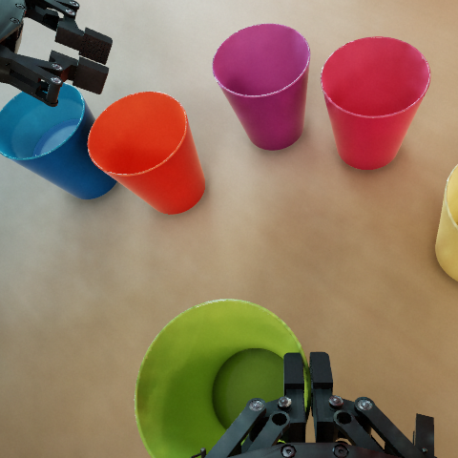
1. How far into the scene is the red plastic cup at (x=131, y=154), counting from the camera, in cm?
Looking through the camera, the red plastic cup at (x=131, y=154) is about 34.1 cm away.
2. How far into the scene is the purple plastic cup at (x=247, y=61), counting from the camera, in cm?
Looking through the camera, the purple plastic cup at (x=247, y=61) is about 34.5 cm away.
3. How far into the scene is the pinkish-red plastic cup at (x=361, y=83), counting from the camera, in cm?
Looking through the camera, the pinkish-red plastic cup at (x=361, y=83) is about 33.3 cm away.
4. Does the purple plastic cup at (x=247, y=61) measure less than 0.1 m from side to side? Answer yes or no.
yes
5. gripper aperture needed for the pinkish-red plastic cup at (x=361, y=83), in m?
The estimated width of the pinkish-red plastic cup at (x=361, y=83) is 0.072 m.
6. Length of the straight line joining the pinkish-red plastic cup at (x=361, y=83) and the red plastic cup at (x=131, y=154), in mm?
Going straight from the pinkish-red plastic cup at (x=361, y=83) to the red plastic cup at (x=131, y=154) covers 198 mm.
